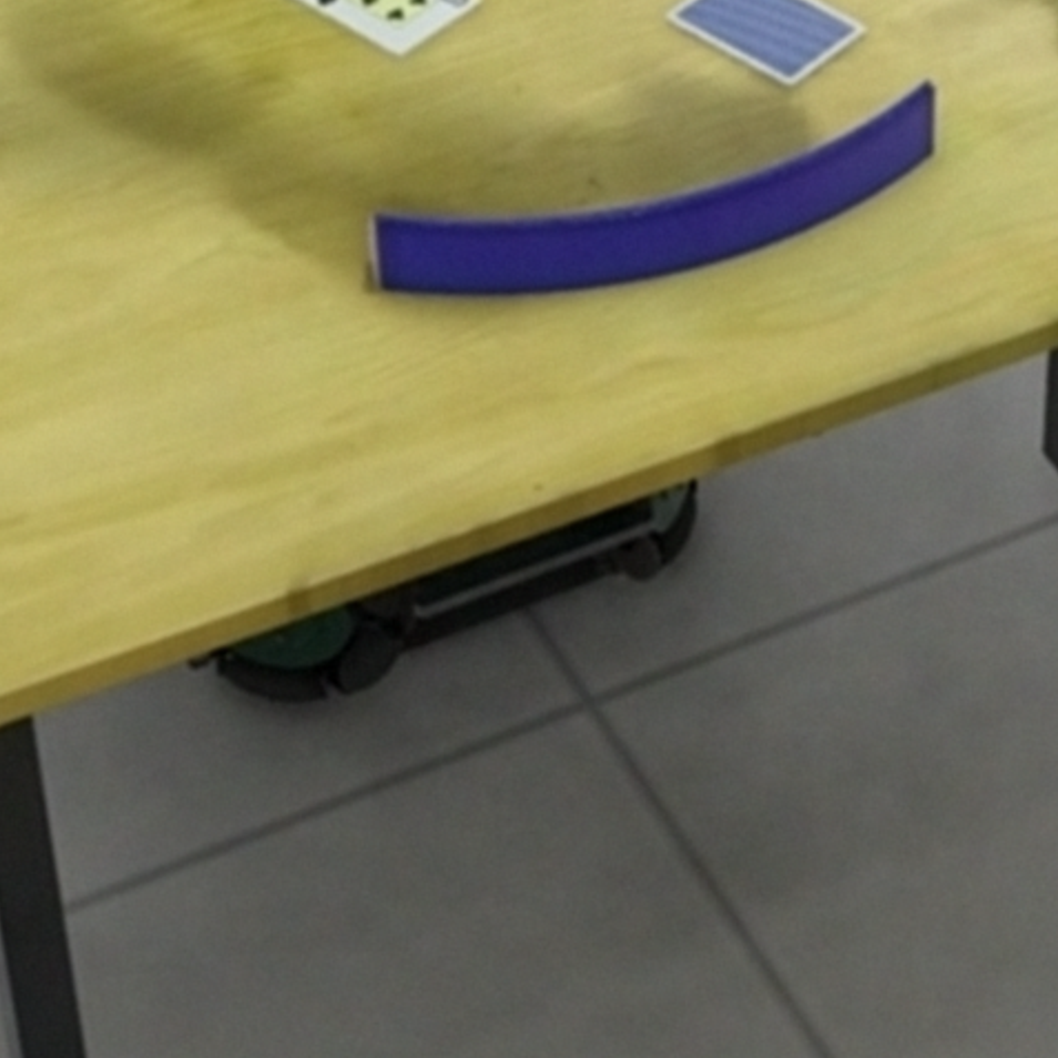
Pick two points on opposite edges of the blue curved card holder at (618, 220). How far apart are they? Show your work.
True size ≈ 28.2 cm
Opposite edges: (377, 279), (935, 144)
Size in the image = √((935 - 377)² + (279 - 144)²) = 574 px
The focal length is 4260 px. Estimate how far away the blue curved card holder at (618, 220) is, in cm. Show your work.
Distance = focal length × true size / size in the image = 4260 × 28.2 / 574 = 209.3 cm
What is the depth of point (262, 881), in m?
2.68
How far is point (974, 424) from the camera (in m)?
3.03
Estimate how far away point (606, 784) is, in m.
2.75
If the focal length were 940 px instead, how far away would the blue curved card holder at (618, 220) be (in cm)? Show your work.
Distance = focal length × true size / size in the image = 940 × 28.2 / 574 = 46.2 cm
